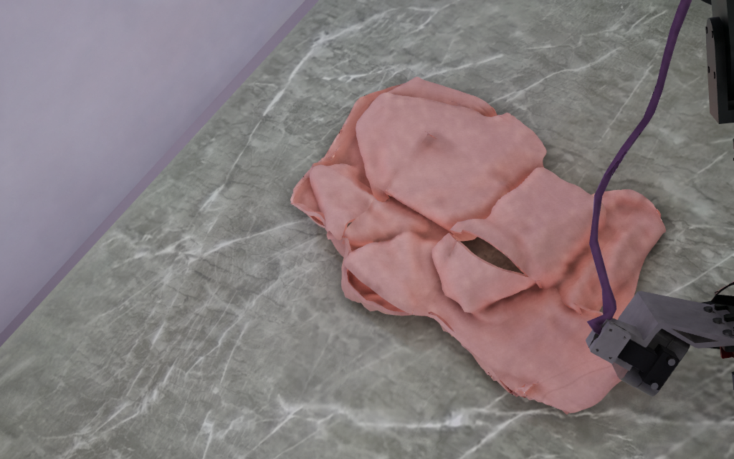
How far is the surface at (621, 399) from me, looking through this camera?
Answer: The z-distance from the camera to the surface at (621, 399) is 0.830 m.
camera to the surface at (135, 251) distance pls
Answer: From where the picture was taken, the surface at (135, 251) is about 0.986 m away.
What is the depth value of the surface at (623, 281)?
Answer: Looking through the camera, the surface at (623, 281) is about 0.863 m away.
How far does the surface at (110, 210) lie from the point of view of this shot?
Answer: The surface at (110, 210) lies at roughly 1.035 m from the camera.
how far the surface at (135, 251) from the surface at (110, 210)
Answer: Going straight from the surface at (135, 251) to the surface at (110, 210) covers 0.071 m.
